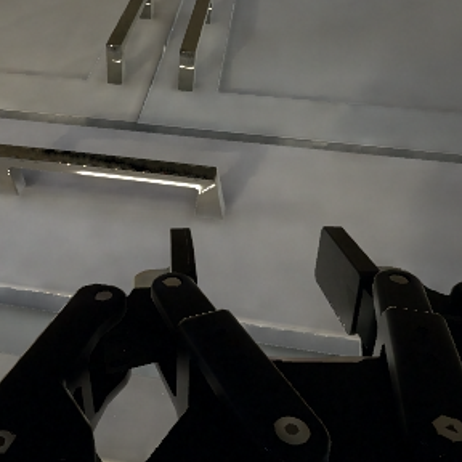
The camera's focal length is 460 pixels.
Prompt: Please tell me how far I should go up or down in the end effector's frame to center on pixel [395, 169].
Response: The gripper should go 0.6 inches down.

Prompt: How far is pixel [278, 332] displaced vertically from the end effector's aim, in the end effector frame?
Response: It's 2.7 inches down.

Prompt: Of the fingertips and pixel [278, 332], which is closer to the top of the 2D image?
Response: The fingertips are nearer the top of the 2D image than pixel [278, 332].

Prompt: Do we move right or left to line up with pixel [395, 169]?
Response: Looks like right.

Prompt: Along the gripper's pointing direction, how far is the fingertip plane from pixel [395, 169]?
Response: Around 6.0 inches forward.

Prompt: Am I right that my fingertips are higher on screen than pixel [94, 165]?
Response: No.

